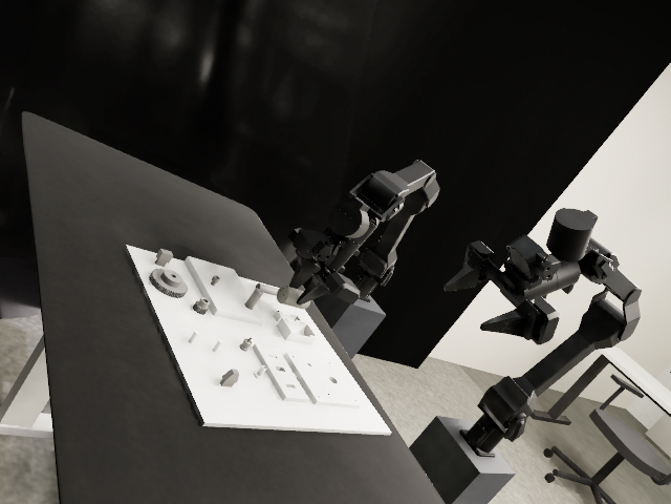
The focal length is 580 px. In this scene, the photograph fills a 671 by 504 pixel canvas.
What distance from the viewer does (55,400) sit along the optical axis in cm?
60.4

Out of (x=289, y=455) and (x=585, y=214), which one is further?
(x=585, y=214)

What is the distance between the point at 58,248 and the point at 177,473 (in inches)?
15.77

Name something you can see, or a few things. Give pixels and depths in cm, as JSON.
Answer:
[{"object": "large grey gear", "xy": [167, 282], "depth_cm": 91.2}]

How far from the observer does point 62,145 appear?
1156 millimetres

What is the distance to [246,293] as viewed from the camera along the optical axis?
1.055 m

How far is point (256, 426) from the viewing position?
769mm

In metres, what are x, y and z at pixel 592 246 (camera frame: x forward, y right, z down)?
(0.902, 0.398, -0.009)

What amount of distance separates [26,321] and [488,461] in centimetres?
152.4

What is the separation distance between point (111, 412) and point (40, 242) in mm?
320

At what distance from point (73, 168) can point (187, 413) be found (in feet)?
2.000

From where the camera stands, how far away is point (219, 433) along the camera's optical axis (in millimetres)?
720

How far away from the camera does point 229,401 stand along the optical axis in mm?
775

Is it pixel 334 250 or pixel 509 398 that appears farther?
pixel 509 398

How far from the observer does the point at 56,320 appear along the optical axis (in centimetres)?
70.9

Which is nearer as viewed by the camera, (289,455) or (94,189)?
(289,455)

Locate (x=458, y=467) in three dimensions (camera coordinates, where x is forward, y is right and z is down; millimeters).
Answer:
(1109, 235, 410)

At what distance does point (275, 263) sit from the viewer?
52.46 inches
